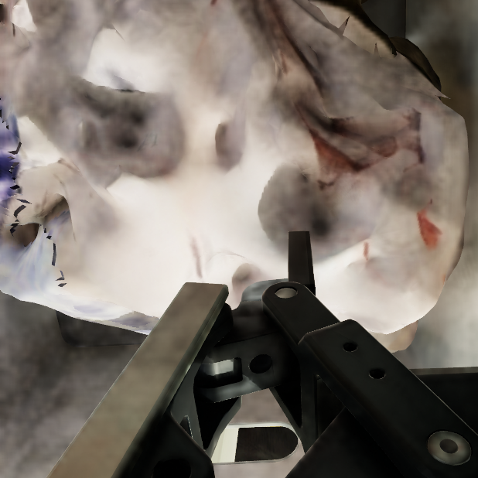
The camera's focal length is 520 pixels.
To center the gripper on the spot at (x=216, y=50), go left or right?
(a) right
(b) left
(b)
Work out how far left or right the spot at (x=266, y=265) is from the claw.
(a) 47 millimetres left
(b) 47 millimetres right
(a)
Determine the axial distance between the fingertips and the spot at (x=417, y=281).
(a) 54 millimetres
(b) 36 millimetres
(b)
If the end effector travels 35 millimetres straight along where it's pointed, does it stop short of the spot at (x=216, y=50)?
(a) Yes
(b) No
(a)
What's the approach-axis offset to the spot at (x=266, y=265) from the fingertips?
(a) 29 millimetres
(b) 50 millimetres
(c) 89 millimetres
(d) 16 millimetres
(b)
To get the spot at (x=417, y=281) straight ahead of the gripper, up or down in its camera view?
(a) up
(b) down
(b)
